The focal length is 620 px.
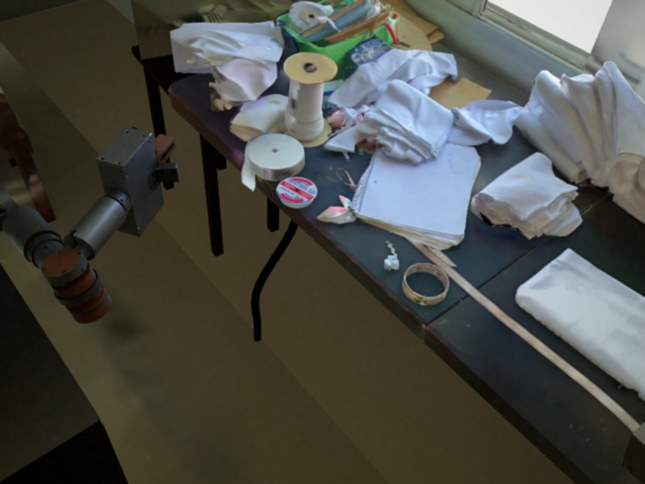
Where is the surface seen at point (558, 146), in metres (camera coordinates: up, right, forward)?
(0.210, 0.521, 1.359)

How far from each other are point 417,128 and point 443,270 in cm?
37.6

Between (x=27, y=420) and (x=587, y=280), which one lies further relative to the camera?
(x=587, y=280)

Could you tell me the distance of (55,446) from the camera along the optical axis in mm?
333

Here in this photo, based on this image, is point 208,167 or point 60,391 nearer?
point 60,391

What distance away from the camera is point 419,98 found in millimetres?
1412

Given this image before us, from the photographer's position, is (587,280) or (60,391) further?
(587,280)

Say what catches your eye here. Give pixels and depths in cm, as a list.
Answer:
- white elastic roll (285, 165): 126.5 cm
- white spiral notebook (407, 194): 125.3 cm

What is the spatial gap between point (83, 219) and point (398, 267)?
0.549 meters

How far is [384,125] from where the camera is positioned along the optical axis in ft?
4.431

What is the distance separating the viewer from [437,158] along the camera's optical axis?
1340mm

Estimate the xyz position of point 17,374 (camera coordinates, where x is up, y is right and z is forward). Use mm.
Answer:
(-77, -179, 360)

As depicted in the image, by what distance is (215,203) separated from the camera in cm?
208.2

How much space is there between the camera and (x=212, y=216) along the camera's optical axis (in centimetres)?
211.3

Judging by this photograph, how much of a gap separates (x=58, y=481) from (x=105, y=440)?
0.108 feet

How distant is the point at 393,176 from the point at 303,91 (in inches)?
10.16

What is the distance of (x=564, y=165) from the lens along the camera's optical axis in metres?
1.326

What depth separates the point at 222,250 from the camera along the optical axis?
2264 millimetres
